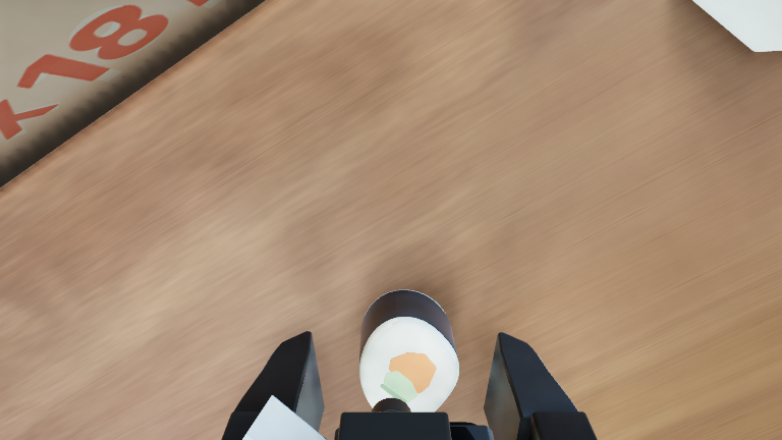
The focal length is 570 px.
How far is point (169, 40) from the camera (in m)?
0.178
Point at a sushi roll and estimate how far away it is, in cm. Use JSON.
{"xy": [393, 360], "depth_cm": 16.6}
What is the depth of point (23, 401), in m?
0.206
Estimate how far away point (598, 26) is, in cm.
16.0
